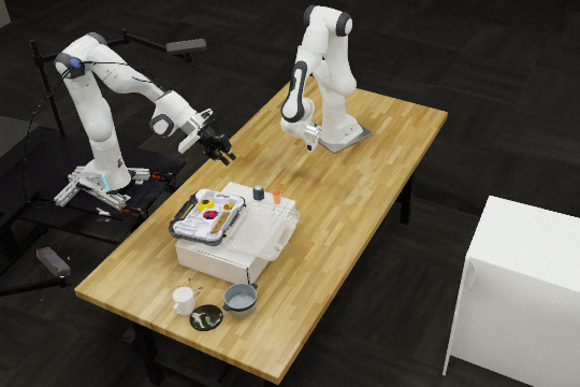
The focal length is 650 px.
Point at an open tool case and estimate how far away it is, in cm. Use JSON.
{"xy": [257, 223], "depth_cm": 265.8}
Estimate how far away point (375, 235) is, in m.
3.830
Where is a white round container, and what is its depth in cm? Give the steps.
Position in the image: (186, 295)
Endpoints: (183, 287), (183, 314)
Apparent size = 314 − 287 = 27 px
Real size ≈ 10.3 cm
Distance from the camera = focal length × real size ÷ apparent size = 650 × 10.3 ÷ 27 = 248.0 cm
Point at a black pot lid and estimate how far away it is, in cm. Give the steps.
Position in the image: (199, 319)
Endpoints: (190, 317), (223, 317)
Apparent size = 223 − 190 = 33 px
Real size ≈ 12.1 cm
Distance from the camera = focal length × real size ÷ apparent size = 650 × 12.1 ÷ 33 = 238.3 cm
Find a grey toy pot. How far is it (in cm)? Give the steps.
Position in the image: (241, 294)
Endpoints: (238, 317), (240, 283)
Apparent size = √((240 − 238)² + (317 − 283)²) = 34 px
Real size ≈ 13.4 cm
Distance from the camera = focal length × real size ÷ apparent size = 650 × 13.4 ÷ 34 = 256.2 cm
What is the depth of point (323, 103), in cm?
315.5
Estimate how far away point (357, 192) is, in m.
2.992
